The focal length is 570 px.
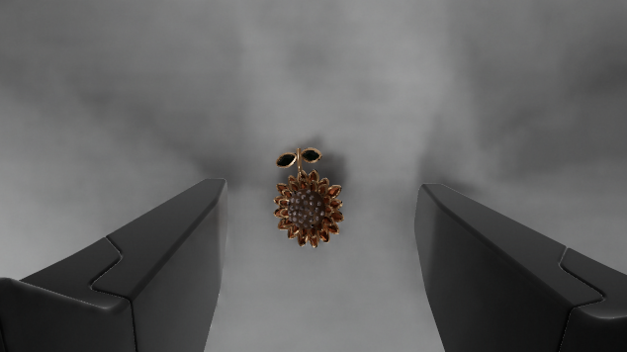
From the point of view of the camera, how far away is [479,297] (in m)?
0.083

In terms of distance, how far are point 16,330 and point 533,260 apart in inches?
2.36

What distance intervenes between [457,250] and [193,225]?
0.041m

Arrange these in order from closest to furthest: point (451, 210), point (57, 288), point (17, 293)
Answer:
point (17, 293) < point (57, 288) < point (451, 210)

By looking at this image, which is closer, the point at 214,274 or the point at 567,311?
the point at 567,311

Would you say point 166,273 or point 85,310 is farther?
point 166,273

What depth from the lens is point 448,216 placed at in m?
0.093

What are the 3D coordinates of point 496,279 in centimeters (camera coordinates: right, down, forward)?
(2.4, 1.4, 7.8)

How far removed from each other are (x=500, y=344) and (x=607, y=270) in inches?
0.65

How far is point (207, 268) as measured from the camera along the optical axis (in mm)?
91

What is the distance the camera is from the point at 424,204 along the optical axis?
0.348 feet

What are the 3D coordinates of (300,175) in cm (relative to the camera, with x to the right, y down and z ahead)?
(-0.3, 0.0, 11.3)

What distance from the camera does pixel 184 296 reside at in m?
0.080

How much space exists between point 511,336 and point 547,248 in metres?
0.013

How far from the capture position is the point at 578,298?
6.4 cm

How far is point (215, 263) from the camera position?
0.096 m

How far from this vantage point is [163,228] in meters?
0.080
